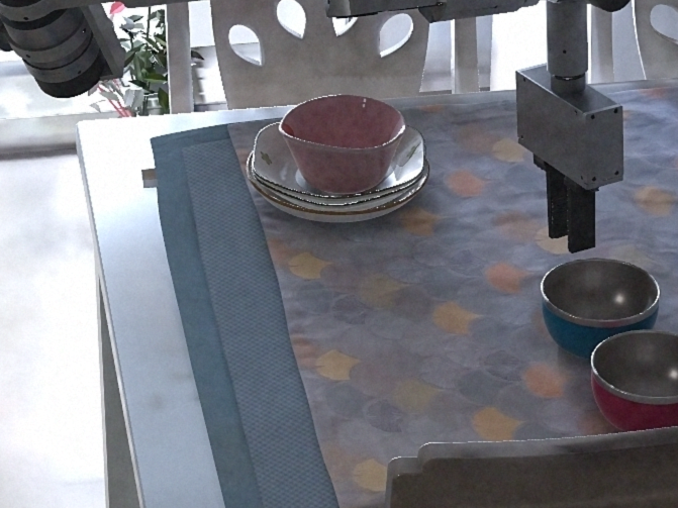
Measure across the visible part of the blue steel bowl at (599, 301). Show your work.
Real size ≈ 12.8 cm
Edge pixels: (545, 326), (651, 275)
Size in pixels = √((651 − 545)² + (326 − 275)²) = 118 px
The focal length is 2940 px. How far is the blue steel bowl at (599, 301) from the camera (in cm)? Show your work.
Depth = focal length × real size ÷ size in pixels = 2940 × 12.8 ÷ 118 = 318.9 cm
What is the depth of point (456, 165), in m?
3.378
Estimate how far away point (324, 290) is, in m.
3.153
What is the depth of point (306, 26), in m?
3.605
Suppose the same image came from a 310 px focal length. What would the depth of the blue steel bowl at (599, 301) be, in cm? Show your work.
Depth = focal length × real size ÷ size in pixels = 310 × 12.8 ÷ 118 = 33.6 cm
